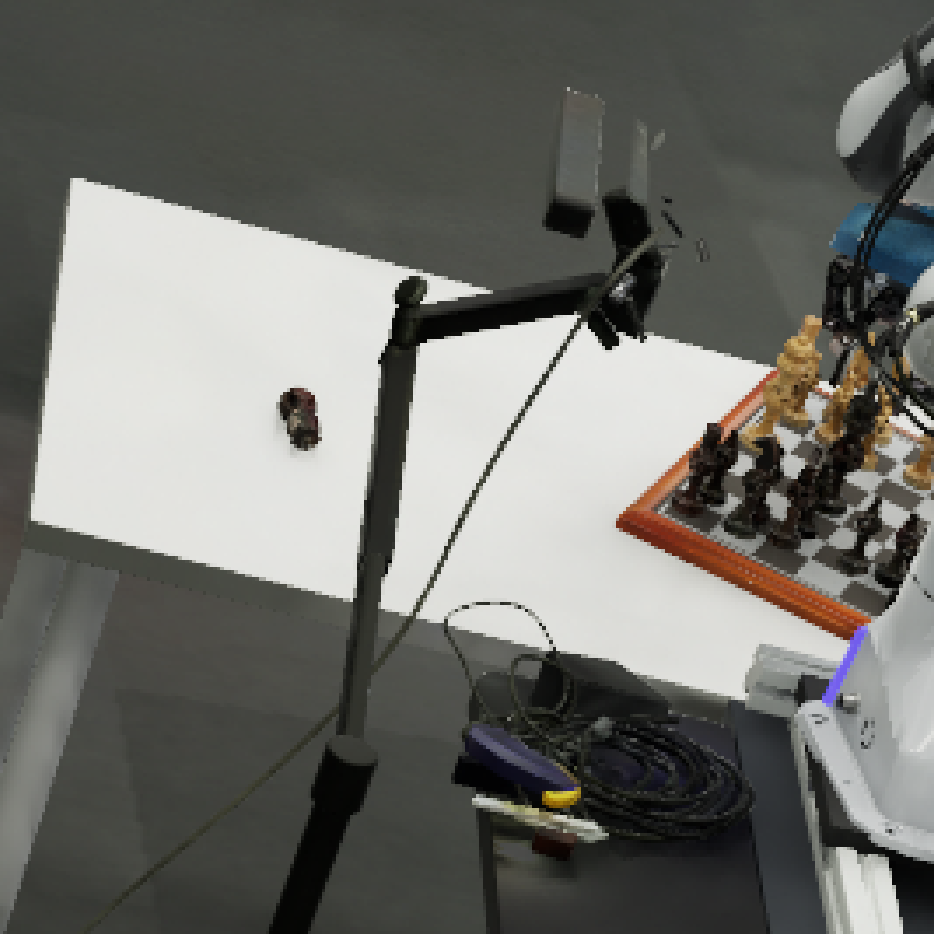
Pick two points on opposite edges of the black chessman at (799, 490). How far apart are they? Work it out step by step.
True span ≈ 8.7 cm
Edge pixels: (780, 549), (813, 451)
Apparent span = sqrt((813 - 780)^2 + (549 - 451)^2) = 103 px
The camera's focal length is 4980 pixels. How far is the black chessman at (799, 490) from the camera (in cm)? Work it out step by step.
Distance from the camera = focal length * true span / apparent span = 4980 * 8.7 / 103 = 420.6 cm
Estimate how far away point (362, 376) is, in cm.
409.8
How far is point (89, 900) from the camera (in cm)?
463.7
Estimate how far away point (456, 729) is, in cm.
512.3
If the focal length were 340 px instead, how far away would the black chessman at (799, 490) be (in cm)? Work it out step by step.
Distance from the camera = focal length * true span / apparent span = 340 * 8.7 / 103 = 28.7 cm
